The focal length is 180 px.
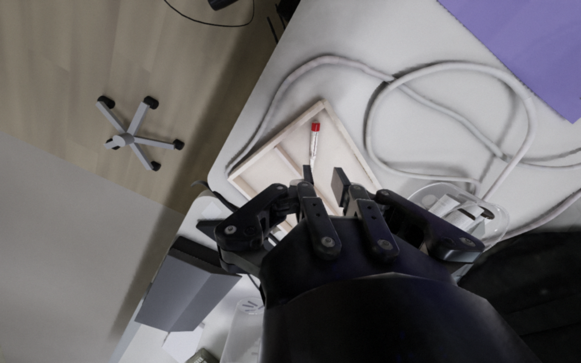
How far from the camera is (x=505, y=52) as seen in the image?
8.12 inches

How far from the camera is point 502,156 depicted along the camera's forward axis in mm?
255

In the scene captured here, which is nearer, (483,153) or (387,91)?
(387,91)

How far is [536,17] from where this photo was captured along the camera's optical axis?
19.1cm

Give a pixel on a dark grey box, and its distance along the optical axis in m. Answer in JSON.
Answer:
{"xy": [174, 301], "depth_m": 0.388}

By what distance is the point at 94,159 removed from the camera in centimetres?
107.3

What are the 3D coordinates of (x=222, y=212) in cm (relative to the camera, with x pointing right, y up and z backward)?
(-12.8, -5.9, -33.3)

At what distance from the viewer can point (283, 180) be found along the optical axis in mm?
295

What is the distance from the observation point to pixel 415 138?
0.26 meters

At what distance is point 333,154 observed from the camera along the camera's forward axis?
0.27 metres

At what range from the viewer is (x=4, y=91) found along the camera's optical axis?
89.8 centimetres

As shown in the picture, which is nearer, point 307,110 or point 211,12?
point 307,110

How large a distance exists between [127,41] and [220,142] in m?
0.56

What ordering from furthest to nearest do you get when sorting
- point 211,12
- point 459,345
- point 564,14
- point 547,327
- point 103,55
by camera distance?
point 103,55 → point 211,12 → point 547,327 → point 564,14 → point 459,345

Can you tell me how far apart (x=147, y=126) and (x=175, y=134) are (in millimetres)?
152

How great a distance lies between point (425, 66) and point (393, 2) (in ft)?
0.26

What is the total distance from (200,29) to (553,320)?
50.78 inches

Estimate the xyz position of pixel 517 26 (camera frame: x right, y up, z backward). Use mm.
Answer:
(251, 171, -195)
